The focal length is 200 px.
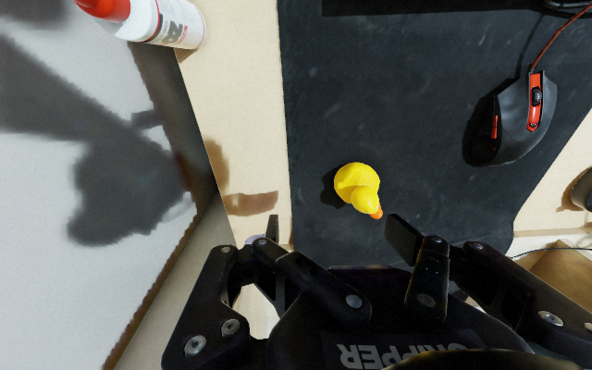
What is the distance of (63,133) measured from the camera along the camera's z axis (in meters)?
0.390

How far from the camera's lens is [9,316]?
0.304 metres

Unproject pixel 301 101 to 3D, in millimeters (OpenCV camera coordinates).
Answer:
(6, -104, 245)

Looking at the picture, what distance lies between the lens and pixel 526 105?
22.6cm

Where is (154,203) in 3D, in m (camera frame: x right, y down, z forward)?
(-0.446, 0.057, 0.623)

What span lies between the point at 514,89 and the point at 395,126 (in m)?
0.130

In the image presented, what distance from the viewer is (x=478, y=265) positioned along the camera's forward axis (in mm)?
104

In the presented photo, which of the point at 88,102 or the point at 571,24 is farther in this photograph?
the point at 88,102

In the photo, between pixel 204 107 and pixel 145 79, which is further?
pixel 145 79

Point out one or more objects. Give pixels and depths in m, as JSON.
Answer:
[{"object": "yellow rubber duck", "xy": [351, 188], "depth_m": 0.280}]

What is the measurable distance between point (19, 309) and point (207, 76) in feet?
1.569

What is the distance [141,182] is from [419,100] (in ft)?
2.283

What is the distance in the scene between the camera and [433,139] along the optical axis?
0.903 ft

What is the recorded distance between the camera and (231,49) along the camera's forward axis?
21.8 centimetres

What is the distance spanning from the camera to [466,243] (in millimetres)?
109

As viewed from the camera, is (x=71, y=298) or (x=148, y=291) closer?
(x=71, y=298)

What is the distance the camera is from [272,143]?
0.277m
